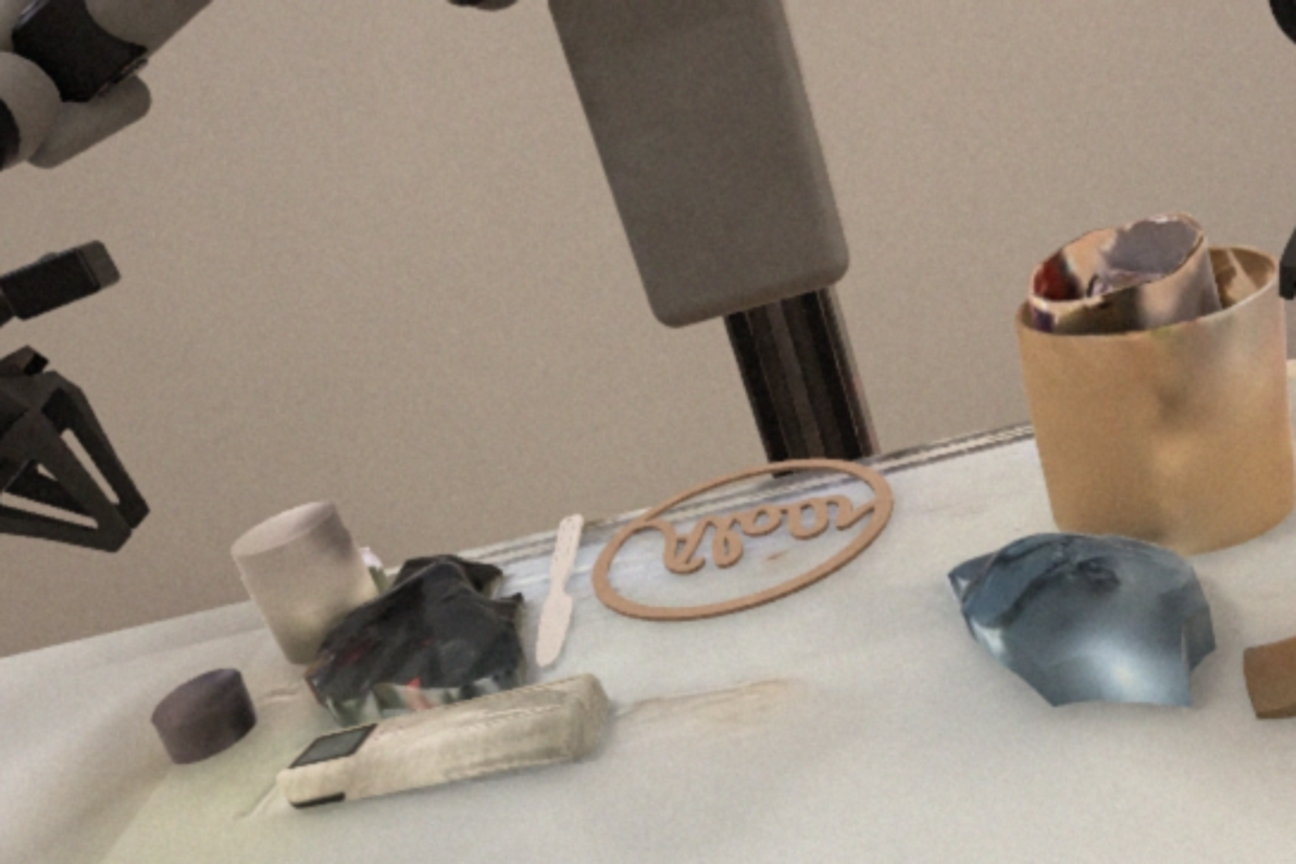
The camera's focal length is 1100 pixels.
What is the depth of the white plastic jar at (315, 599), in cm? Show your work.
Physical size ≈ 6.8 cm
Opposite edges: (267, 624), (368, 573)
Size in pixels = √((368 − 267)² + (624 − 573)²) = 113 px
Distance = focal length × physical size ÷ size in pixels = 1100 × 6.8 ÷ 113 = 66.2 cm
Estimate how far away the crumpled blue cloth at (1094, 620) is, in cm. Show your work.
Physical size ≈ 9.8 cm
Opposite edges: (962, 620), (1212, 620)
Size in pixels = 1212 − 962 = 250 px
Distance = focal length × physical size ÷ size in pixels = 1100 × 9.8 ÷ 250 = 43.1 cm
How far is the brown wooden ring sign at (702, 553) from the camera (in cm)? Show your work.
Physical size ≈ 18.3 cm
Opposite edges: (593, 590), (890, 491)
Size in pixels = √((890 − 593)² + (590 − 491)²) = 313 px
Distance = focal length × physical size ÷ size in pixels = 1100 × 18.3 ÷ 313 = 64.3 cm
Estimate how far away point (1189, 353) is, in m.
0.452
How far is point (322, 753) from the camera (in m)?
0.542
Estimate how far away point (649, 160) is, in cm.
85.6
